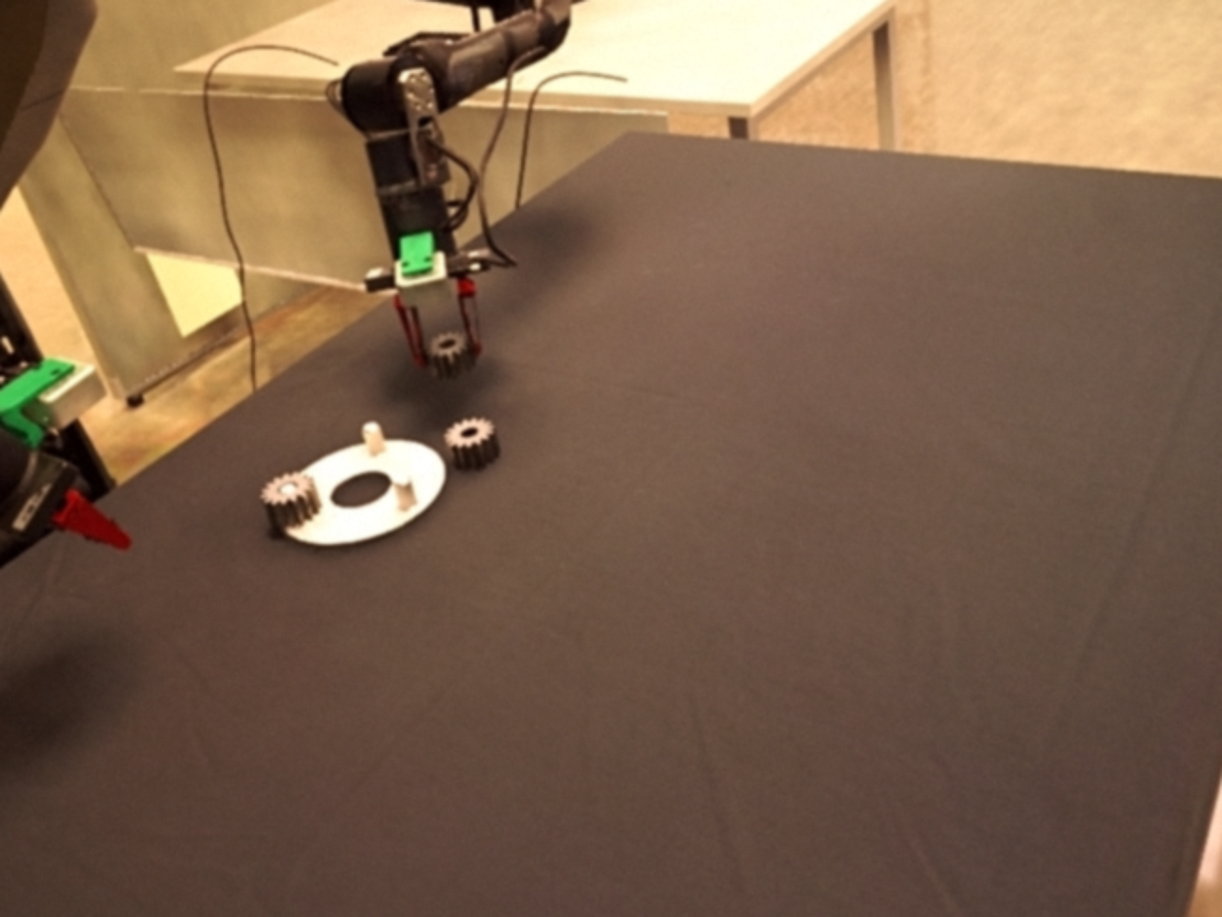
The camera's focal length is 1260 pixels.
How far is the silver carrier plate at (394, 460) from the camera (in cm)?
107.3
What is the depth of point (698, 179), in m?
1.52
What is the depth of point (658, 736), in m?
0.76
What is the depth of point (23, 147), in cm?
115.1
